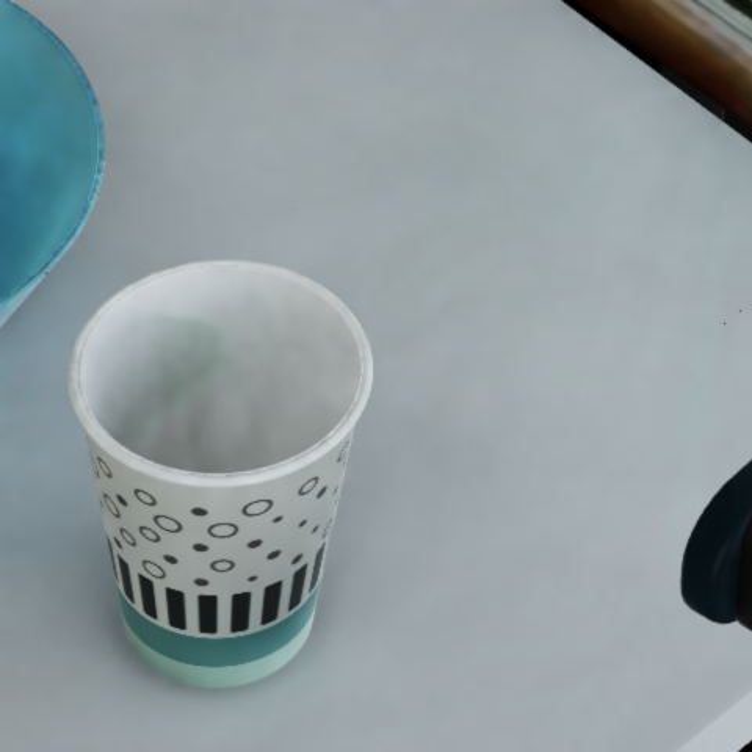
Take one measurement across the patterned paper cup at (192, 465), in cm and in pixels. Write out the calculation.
Physical size ≈ 7.7 cm
Opposite edges: (86, 438), (338, 502)
Size in the image = sqrt((338 - 86)^2 + (502 - 438)^2) = 260 px
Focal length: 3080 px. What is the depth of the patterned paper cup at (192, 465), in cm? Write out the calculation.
Depth = focal length * physical size / size in the image = 3080 * 7.7 / 260 = 91.2 cm
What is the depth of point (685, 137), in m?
1.106
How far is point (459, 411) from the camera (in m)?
1.015
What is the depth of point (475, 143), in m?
1.096
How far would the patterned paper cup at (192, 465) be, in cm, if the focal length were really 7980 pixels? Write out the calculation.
Depth = focal length * physical size / size in the image = 7980 * 7.7 / 260 = 236.3 cm
